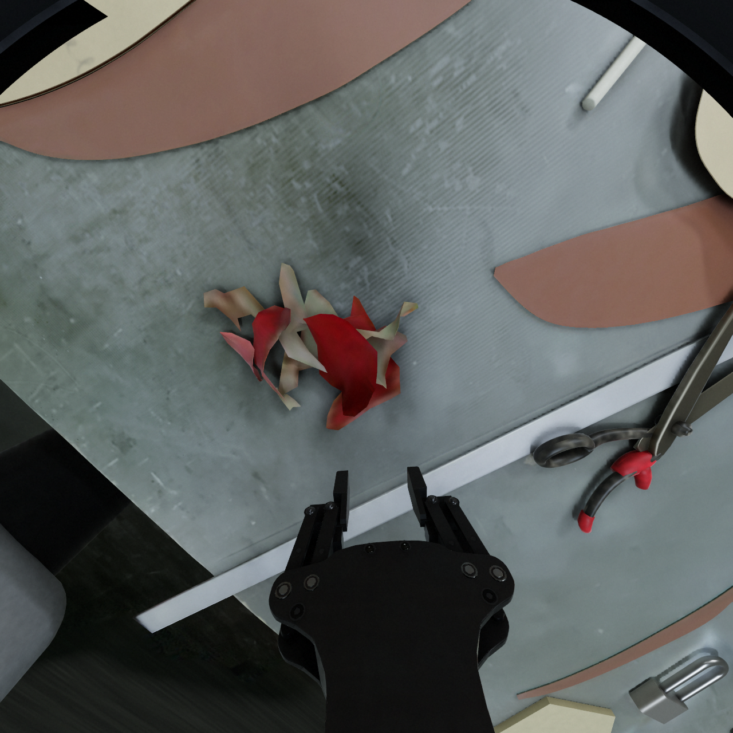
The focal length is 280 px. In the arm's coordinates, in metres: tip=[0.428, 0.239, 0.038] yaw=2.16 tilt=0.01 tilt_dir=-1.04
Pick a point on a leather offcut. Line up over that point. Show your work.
Leather offcut: pixel (352, 355)
Going straight down, the gripper lands at: (374, 438)
Gap right in the image ≈ -0.013 m
Gap up in the image ≈ 0.074 m
Image right, in the arm's axes = (cos(yaw), sin(yaw)) = (cos(2.16), sin(2.16)) = (-0.556, 0.831)
Image up, in the arm's axes = (-sin(yaw), cos(yaw)) = (-0.831, -0.556)
Move = gap right * image right + gap up * image up = -0.013 * (-0.556, 0.831) + 0.074 * (-0.831, -0.556) = (-0.054, -0.052) m
Target = tip + move = (0.428, 0.239) + (-0.054, -0.052) = (0.374, 0.187) m
Distance to move = sqrt((-0.054)^2 + (-0.052)^2) = 0.075 m
Lined up before moving (within 0.02 m)? 0.075 >= 0.02, so no
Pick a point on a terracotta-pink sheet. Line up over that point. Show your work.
Terracotta-pink sheet: pixel (239, 44)
Going straight down, the gripper lands at: (374, 438)
Gap right in the image ≈ -0.068 m
Gap up in the image ≈ 0.245 m
Image right, in the arm's axes = (cos(yaw), sin(yaw)) = (cos(2.16), sin(2.16)) = (-0.556, 0.831)
Image up, in the arm's axes = (-sin(yaw), cos(yaw)) = (-0.831, -0.556)
Move = gap right * image right + gap up * image up = -0.068 * (-0.556, 0.831) + 0.245 * (-0.831, -0.556) = (-0.166, -0.193) m
Target = tip + move = (0.428, 0.239) + (-0.166, -0.193) = (0.262, 0.046) m
Distance to move = sqrt((-0.166)^2 + (-0.193)^2) = 0.255 m
Lined up before moving (within 0.02 m)? 0.255 >= 0.02, so no
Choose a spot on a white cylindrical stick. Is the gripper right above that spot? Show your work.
White cylindrical stick: pixel (606, 77)
Going straight down, the gripper lands at: (374, 438)
Gap right in the image ≈ 0.133 m
Gap up in the image ≈ 0.225 m
Image right, in the arm's axes = (cos(yaw), sin(yaw)) = (cos(2.16), sin(2.16)) = (-0.556, 0.831)
Image up, in the arm's axes = (-sin(yaw), cos(yaw)) = (-0.831, -0.556)
Move = gap right * image right + gap up * image up = 0.133 * (-0.556, 0.831) + 0.225 * (-0.831, -0.556) = (-0.261, -0.015) m
Target = tip + move = (0.428, 0.239) + (-0.261, -0.015) = (0.167, 0.224) m
Distance to move = sqrt((-0.261)^2 + (-0.015)^2) = 0.261 m
Lined up (within 0.02 m)? 0.261 >= 0.02, so no
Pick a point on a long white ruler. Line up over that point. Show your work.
Long white ruler: pixel (646, 380)
Going straight down, the gripper lands at: (374, 438)
Gap right in the image ≈ 0.208 m
Gap up in the image ≈ 0.044 m
Image right, in the arm's axes = (cos(yaw), sin(yaw)) = (cos(2.16), sin(2.16)) = (-0.556, 0.831)
Image up, in the arm's axes = (-sin(yaw), cos(yaw)) = (-0.831, -0.556)
Move = gap right * image right + gap up * image up = 0.208 * (-0.556, 0.831) + 0.044 * (-0.831, -0.556) = (-0.152, 0.148) m
Target = tip + move = (0.428, 0.239) + (-0.152, 0.148) = (0.276, 0.387) m
Distance to move = sqrt((-0.152)^2 + 0.148^2) = 0.212 m
Lined up before moving (within 0.02 m)? 0.212 >= 0.02, so no
